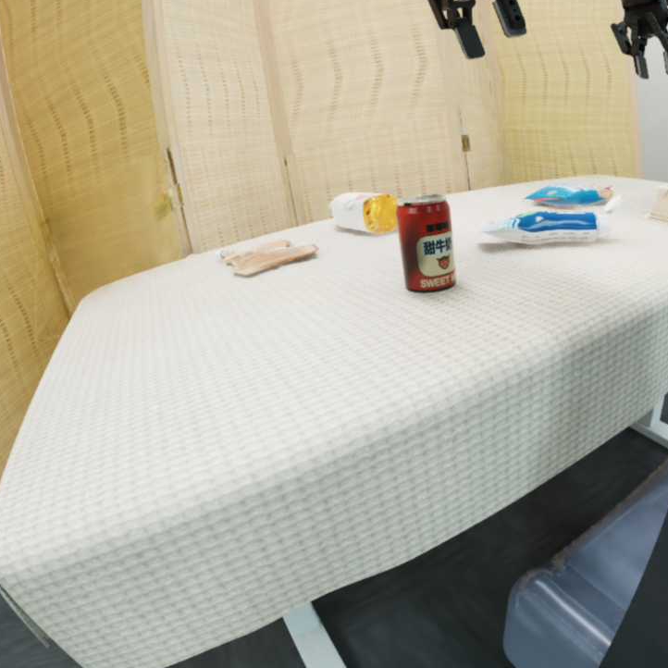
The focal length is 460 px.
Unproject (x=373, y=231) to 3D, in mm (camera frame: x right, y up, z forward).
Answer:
(61, 164, 723)

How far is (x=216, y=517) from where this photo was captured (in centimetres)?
23.5

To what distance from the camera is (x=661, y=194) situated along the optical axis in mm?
581

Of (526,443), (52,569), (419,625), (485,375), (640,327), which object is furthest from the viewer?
(419,625)

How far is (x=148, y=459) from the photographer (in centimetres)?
25.9

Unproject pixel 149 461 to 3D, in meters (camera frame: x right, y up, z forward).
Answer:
(-0.113, -0.075, 0.257)

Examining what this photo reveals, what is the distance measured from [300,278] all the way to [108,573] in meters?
0.407

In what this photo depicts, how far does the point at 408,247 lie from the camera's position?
421 millimetres

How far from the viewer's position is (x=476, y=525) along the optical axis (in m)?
1.007

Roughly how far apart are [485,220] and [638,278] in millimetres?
363

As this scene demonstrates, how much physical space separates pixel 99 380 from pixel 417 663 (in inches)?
29.98

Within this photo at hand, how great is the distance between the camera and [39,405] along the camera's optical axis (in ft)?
1.204

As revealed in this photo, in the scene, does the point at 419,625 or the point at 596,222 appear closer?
the point at 596,222

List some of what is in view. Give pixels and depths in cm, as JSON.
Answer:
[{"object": "red drink can", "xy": [433, 246], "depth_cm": 41.1}, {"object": "blue snack bag", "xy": [556, 194], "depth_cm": 74.5}, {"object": "brown spout pouch", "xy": [275, 250], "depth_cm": 70.6}]

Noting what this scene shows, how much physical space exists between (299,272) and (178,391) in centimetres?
29.2

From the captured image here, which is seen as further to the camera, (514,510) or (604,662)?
(514,510)

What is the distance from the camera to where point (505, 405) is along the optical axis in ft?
0.974

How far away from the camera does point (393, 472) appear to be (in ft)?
0.900
